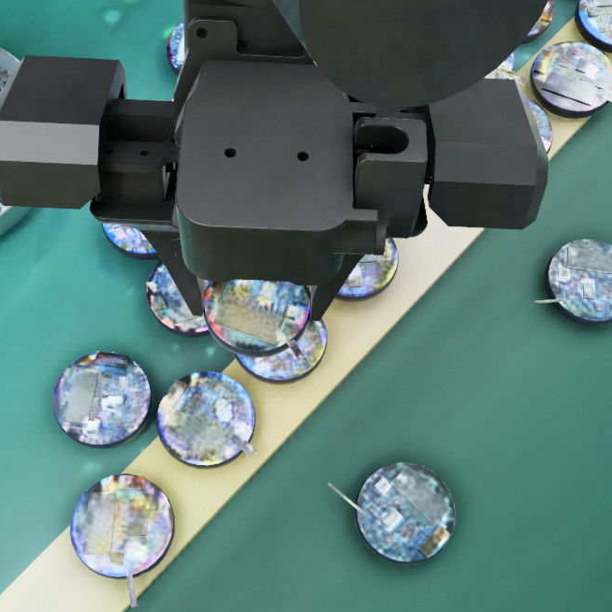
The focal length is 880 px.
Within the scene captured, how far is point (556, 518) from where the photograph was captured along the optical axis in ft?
1.35

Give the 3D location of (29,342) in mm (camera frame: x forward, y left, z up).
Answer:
(422, 133, -17)

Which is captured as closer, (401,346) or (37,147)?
(37,147)

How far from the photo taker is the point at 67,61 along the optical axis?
313 millimetres

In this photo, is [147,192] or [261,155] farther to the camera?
[147,192]

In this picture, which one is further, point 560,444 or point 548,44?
point 548,44

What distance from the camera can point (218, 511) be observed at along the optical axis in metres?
0.40

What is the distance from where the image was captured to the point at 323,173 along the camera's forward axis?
9.54 inches

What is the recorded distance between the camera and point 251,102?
0.25 m

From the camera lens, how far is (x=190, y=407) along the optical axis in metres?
0.40

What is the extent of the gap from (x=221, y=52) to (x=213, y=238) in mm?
58

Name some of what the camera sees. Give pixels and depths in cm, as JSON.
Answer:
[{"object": "round electronic disc", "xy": [411, 520], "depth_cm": 39.8}]

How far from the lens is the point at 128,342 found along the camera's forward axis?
0.42 meters

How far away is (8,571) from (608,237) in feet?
1.11

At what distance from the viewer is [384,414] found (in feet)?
1.40

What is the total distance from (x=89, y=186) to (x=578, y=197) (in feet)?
0.94

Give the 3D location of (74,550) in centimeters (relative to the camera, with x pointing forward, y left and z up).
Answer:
(38.7, 10.3, -10.8)

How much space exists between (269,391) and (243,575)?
85mm
